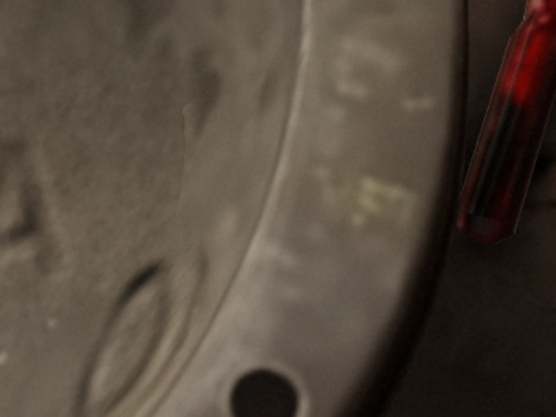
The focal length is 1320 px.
(1) Say which is more distant from the camera: the point at (305,121) or the red handled screwdriver @ (512,142). Reply in plain English.
Solution: It's the red handled screwdriver @ (512,142).
(2) Straight-line distance, the point at (4,31) to the red handled screwdriver @ (512,142)? Reply in plain English.
Solution: Roughly 15.0 cm.
(3) Any idea how far the point at (108,197) is from the point at (305,121)? Reply in plain English.
Solution: The distance is about 11.3 cm.
(4) Compute the depth of the point at (450,359) in camera coordinates. Reply in plain English.
Solution: 38.8 cm, roughly.
(5) I need the actual distance from the point at (2,91) to the point at (199,145), not the on-screen one. Reply in plain English.
Solution: Close to 7.6 cm.
(6) Are the camera and the point at (2,91) separated by more than 60 cm? Write 1 for yes and 0 for no.
Solution: 0
(7) Quick one: depth of the point at (504,375)? Reply in plain English.
Solution: Roughly 38.4 cm from the viewpoint.
(8) Compared with the point at (199,145), is the point at (4,31) farther from the camera? Write 1 for yes and 0 for no.
Solution: 1
